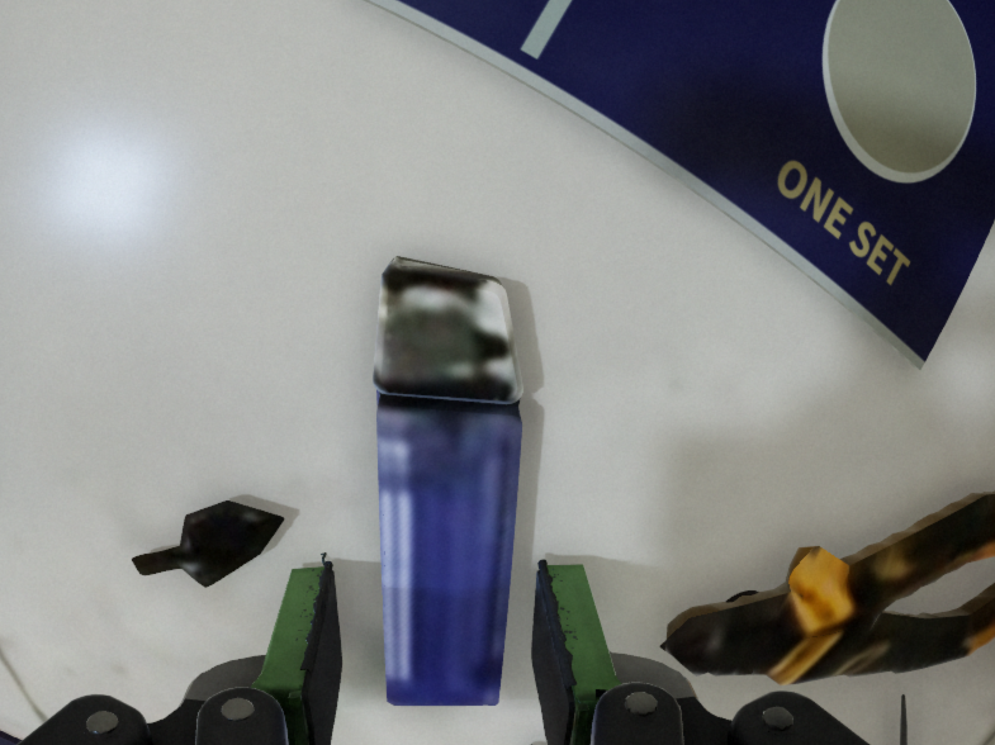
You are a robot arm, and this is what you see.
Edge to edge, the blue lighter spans 0.02 m.
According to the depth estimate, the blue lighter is 0.10 m from the camera.
